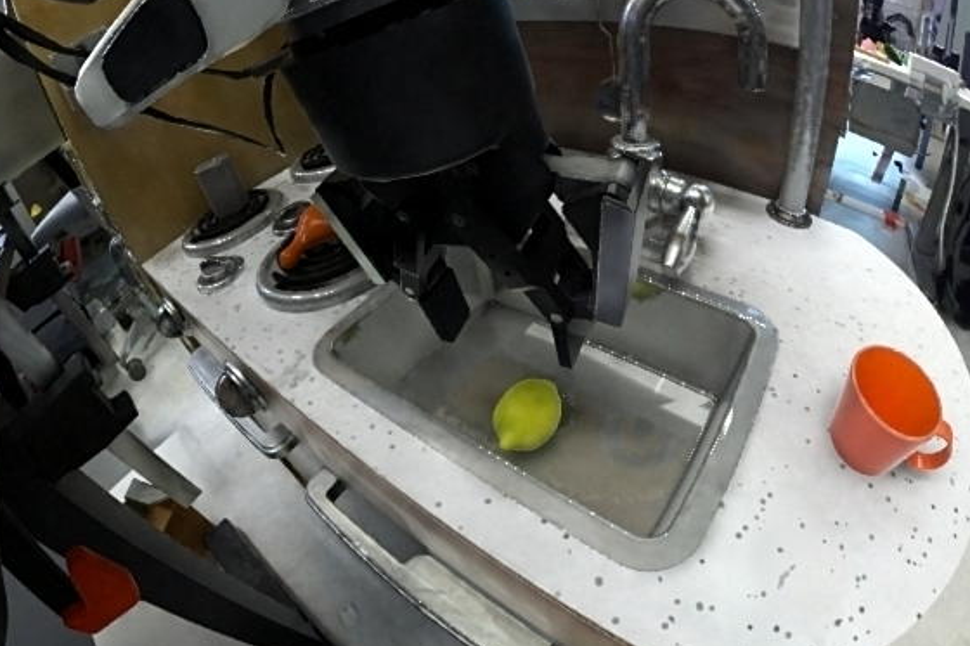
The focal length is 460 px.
check: width of the lemon < 19 mm?
(A) Yes
(B) No
B
